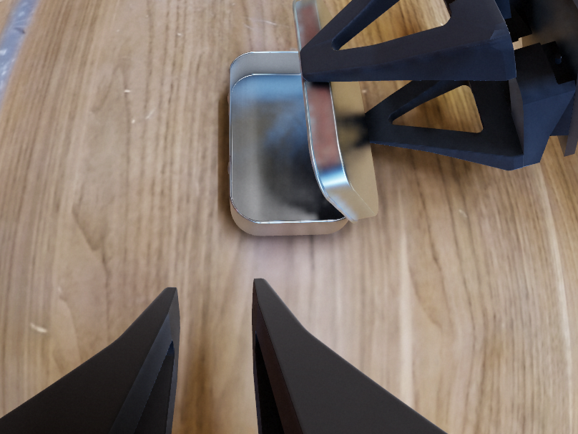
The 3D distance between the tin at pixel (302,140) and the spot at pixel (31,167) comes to 0.152 m.
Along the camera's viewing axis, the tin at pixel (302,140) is 0.222 m out.
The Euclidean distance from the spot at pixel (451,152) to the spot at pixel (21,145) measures 0.232 m.
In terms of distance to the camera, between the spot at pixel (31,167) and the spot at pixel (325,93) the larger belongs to the spot at pixel (31,167).
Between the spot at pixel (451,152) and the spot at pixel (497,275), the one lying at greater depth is the spot at pixel (497,275).
